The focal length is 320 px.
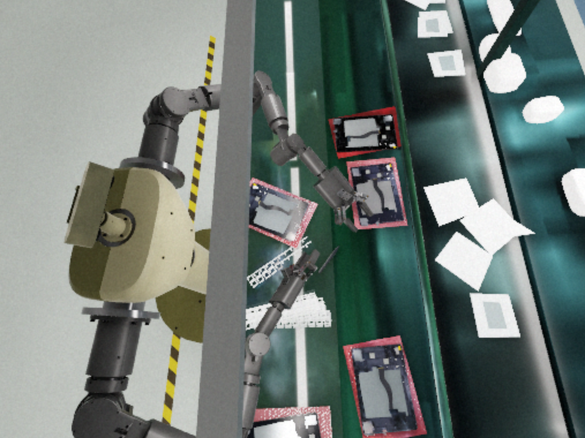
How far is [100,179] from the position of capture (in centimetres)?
58.9

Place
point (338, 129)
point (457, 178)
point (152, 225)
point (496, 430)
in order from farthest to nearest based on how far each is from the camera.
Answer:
point (338, 129) → point (457, 178) → point (496, 430) → point (152, 225)

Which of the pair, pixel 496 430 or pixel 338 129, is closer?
pixel 496 430

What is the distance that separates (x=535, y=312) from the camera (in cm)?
107.7

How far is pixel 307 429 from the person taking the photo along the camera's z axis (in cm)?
100.6

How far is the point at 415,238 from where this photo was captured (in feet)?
3.886

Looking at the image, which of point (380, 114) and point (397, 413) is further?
point (380, 114)

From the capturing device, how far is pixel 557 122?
129.4 centimetres

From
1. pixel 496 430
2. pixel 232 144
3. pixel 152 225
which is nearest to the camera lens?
pixel 232 144

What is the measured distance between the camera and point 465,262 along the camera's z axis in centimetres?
114.5

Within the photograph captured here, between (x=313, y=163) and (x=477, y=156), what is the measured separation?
0.727 meters

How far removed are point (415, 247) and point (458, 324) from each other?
28.8cm

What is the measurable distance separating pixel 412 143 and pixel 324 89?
45.5cm

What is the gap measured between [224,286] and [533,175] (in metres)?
1.304

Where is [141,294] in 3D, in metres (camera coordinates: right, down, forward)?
(-0.330, 0.165, 0.705)

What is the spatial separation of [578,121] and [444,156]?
551 millimetres

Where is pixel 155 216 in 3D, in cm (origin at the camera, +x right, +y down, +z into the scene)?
(-31.1, -0.7, 73.1)

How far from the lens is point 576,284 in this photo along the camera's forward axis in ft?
3.585

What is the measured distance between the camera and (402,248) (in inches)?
46.60

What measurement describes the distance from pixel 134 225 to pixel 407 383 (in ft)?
3.080

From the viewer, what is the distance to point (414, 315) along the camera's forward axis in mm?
1106

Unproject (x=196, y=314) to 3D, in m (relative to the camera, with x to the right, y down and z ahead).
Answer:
(-0.459, 0.456, 1.547)
